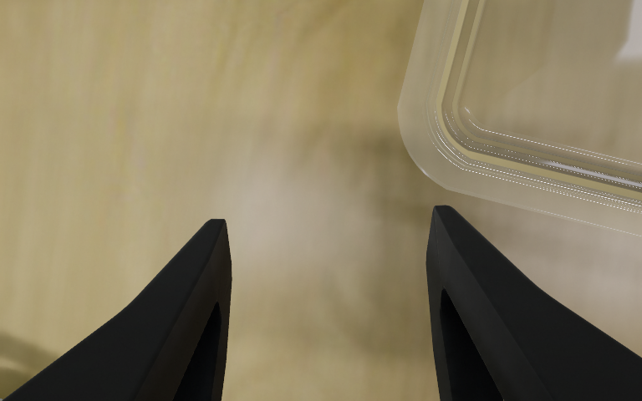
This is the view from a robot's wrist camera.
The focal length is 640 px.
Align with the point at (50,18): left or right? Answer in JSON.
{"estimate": "left"}

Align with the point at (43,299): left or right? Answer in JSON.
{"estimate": "left"}

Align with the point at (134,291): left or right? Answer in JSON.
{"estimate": "left"}

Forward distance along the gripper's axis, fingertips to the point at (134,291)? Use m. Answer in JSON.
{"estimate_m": 0.081}

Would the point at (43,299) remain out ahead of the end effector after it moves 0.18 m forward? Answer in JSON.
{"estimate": false}

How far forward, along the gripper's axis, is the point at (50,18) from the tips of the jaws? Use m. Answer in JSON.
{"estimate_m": 0.145}

